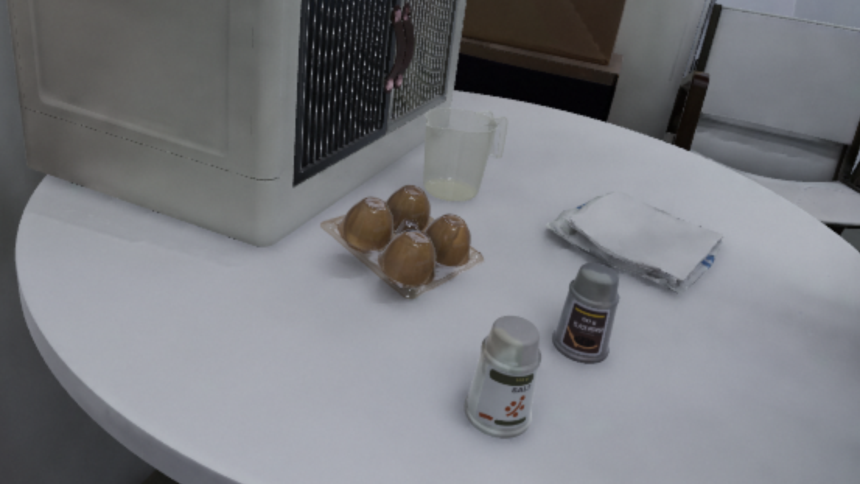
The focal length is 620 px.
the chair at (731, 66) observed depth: 1705 millimeters
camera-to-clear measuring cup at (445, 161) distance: 670 millimeters
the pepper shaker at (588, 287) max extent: 76 millimeters
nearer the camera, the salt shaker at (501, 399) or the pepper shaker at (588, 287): the salt shaker
